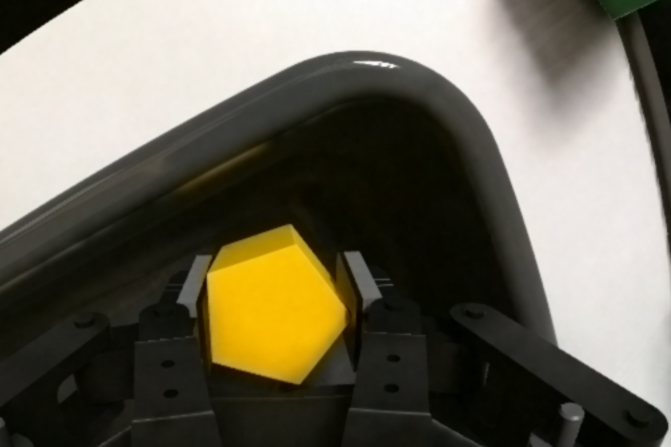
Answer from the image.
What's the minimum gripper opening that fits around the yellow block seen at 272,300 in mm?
41 mm wide.

